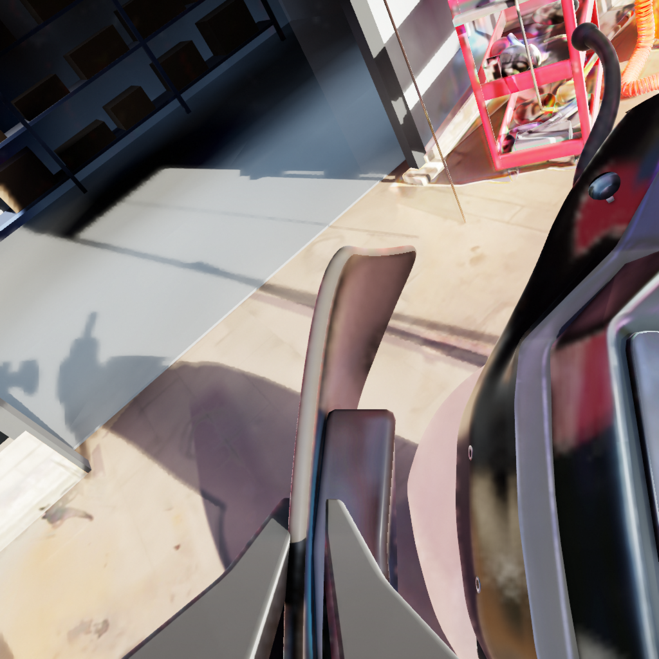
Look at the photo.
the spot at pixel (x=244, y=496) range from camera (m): 1.72
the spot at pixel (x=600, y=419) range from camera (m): 0.23
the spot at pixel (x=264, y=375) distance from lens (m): 2.08
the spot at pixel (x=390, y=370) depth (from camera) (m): 1.80
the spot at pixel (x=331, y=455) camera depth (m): 0.17
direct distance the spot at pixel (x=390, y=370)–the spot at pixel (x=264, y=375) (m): 0.53
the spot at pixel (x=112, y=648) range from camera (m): 1.56
